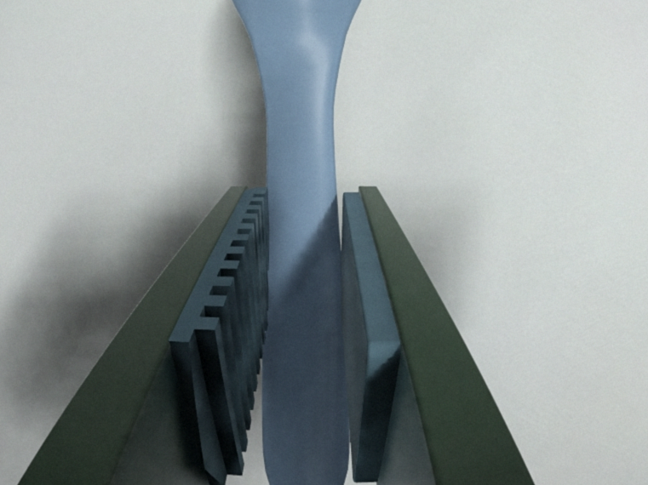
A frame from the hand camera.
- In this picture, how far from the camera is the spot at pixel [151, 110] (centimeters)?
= 14.9
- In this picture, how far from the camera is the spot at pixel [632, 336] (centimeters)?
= 16.6
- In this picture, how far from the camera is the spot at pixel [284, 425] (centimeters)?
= 7.6
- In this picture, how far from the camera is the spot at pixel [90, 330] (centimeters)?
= 15.9
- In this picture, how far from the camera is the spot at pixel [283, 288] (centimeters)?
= 7.9
